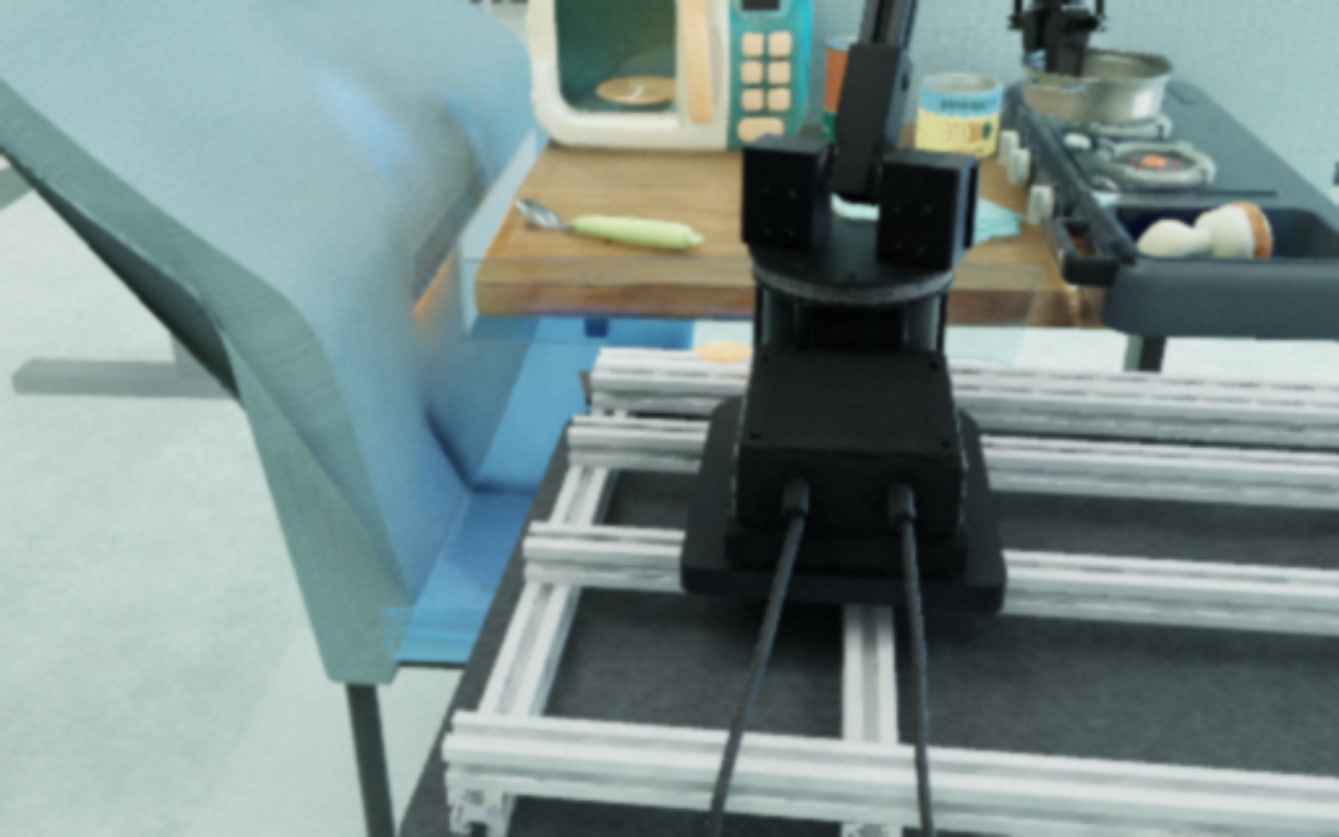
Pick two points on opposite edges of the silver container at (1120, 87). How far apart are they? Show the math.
Real size: about 9.3 cm
Edge pixels: (1023, 85), (1163, 85)
Size in the image = 1163 - 1023 = 140 px
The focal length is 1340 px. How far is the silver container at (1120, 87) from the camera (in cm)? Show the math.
Distance from the camera = focal length * real size / size in the image = 1340 * 9.3 / 140 = 89.0 cm
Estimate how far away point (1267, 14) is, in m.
1.154
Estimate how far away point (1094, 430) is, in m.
0.711
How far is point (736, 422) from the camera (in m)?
0.669
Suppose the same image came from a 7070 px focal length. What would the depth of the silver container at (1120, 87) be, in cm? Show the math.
Distance from the camera = focal length * real size / size in the image = 7070 * 9.3 / 140 = 469.6 cm
